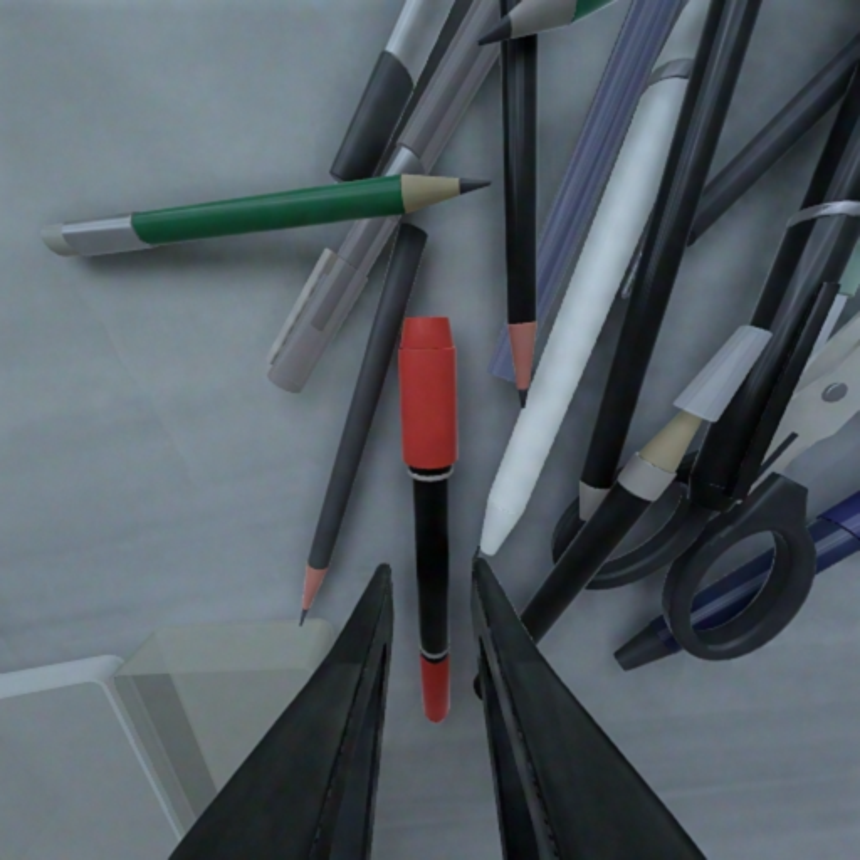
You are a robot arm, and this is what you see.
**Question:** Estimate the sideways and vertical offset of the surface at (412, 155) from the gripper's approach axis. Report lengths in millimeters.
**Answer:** left: 5 millimeters and up: 106 millimeters

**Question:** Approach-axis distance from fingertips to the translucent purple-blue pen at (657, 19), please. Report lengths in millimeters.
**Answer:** about 28 millimeters

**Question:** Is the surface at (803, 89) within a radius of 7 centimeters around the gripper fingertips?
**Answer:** nope

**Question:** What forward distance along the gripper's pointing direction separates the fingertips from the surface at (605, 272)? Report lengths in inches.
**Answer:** about 0.7 inches

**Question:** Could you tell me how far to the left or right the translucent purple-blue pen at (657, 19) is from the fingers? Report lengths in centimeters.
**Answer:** right: 4.3 centimeters

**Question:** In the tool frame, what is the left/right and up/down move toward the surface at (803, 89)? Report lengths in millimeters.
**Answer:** right: 79 millimeters and up: 117 millimeters

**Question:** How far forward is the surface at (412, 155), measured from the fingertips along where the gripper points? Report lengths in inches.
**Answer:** about 1.0 inches

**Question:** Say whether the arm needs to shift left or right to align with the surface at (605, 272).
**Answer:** right

